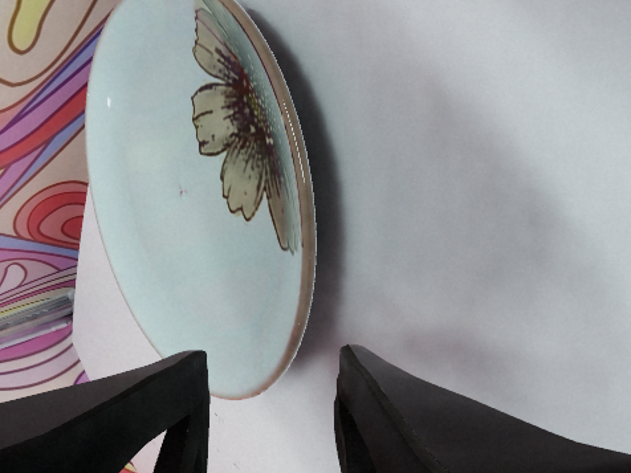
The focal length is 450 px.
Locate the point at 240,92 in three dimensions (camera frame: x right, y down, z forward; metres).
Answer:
(-0.027, -0.054, 0.158)

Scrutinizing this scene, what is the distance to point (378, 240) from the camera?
0.143 metres

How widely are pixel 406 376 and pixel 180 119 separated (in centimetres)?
16.4

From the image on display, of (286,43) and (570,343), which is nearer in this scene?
(570,343)

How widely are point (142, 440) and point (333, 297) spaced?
11.2 centimetres

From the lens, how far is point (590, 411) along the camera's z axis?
10.2cm

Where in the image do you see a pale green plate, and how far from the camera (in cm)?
(223,154), 17.5 cm

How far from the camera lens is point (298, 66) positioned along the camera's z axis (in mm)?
148

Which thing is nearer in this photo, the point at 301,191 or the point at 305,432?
the point at 301,191

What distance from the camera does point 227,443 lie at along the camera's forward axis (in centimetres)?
26.9

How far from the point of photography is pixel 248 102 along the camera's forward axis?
0.156m

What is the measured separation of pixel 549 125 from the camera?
0.317 ft

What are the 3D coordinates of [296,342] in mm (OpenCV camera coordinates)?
(-6, 36, 147)

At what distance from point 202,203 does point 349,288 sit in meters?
0.081

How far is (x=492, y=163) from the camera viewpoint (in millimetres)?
110

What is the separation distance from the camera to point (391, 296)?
0.476 feet

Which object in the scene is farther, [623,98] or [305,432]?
[305,432]

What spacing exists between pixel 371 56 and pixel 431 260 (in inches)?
2.52
